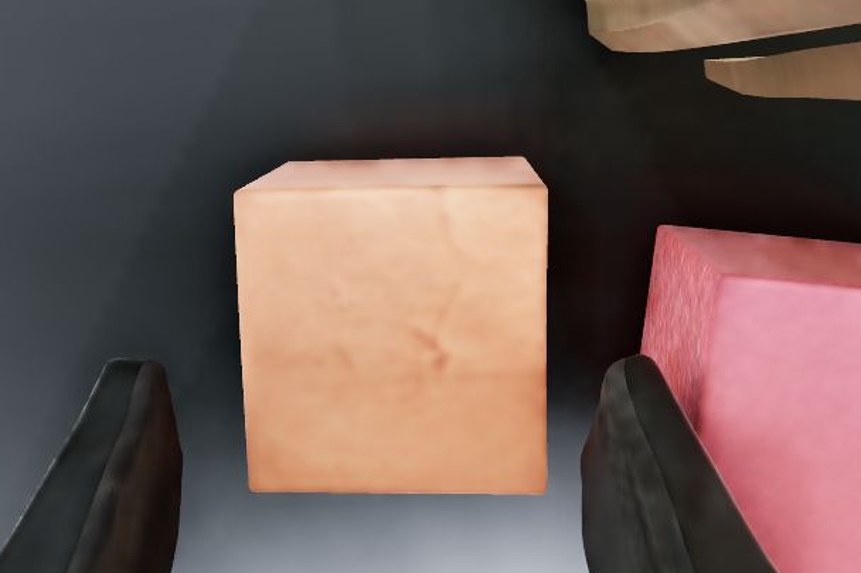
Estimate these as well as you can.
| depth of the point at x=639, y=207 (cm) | 14.0 |
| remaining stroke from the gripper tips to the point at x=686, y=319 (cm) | 0.6 |
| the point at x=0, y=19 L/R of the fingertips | left |
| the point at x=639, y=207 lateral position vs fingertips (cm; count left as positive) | -3.6 |
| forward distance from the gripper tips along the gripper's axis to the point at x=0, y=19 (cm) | 5.2 |
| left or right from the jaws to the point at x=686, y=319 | right |
